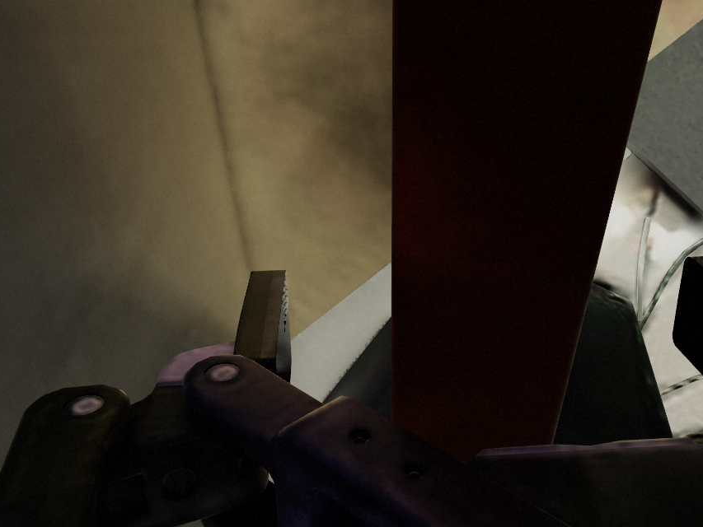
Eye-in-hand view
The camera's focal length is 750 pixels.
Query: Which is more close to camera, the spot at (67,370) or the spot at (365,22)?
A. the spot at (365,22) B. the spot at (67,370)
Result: B
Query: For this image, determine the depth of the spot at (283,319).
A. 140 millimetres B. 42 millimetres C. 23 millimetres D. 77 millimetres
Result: A
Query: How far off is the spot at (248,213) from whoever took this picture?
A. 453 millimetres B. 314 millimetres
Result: A
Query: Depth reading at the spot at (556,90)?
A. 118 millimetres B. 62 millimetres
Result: A
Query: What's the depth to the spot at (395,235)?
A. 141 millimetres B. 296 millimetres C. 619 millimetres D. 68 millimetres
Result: A
